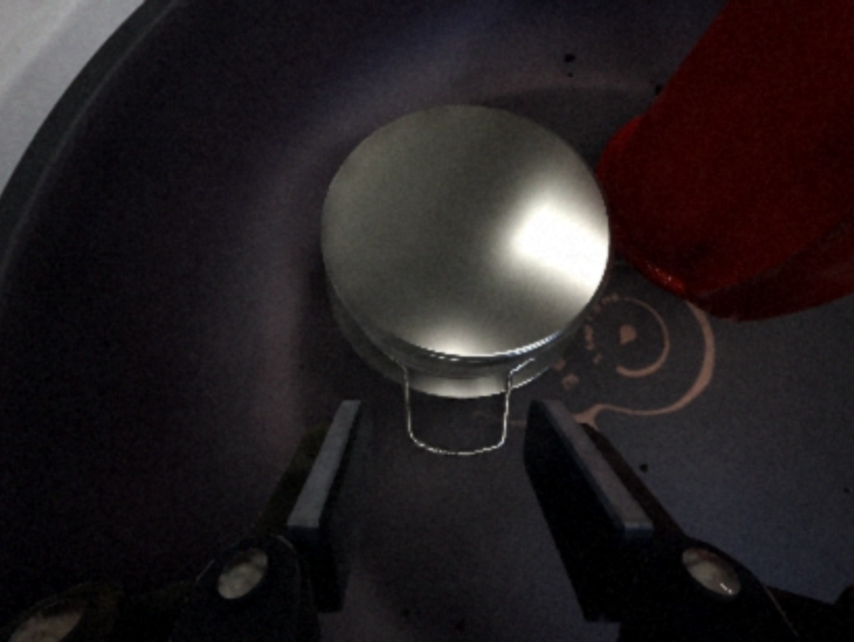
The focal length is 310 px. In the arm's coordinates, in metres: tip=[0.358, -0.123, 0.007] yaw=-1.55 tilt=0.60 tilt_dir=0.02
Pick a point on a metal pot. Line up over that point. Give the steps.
Metal pot: at (425, 238)
Spot straight below the gripper: (445, 426)
Error right in the image ≈ -0.007 m
Error up in the image ≈ 0.051 m
Image right, in the arm's axes = (cos(yaw), sin(yaw)) = (cos(-1.55), sin(-1.55)) = (0.021, -1.000)
Image up, in the arm's axes = (-sin(yaw), cos(yaw)) = (1.000, 0.021)
Move = error right × image right + error up × image up = -0.007 × (0.021, -1.000) + 0.051 × (1.000, 0.021) = (0.051, 0.008) m
New position = tip + move = (0.358, -0.123) + (0.051, 0.008) = (0.409, -0.115) m
Length of the move = √(0.051² + 0.008²) = 0.052 m
Lined up before the move (within 0.02 m)? 0.052 ≥ 0.02, so no
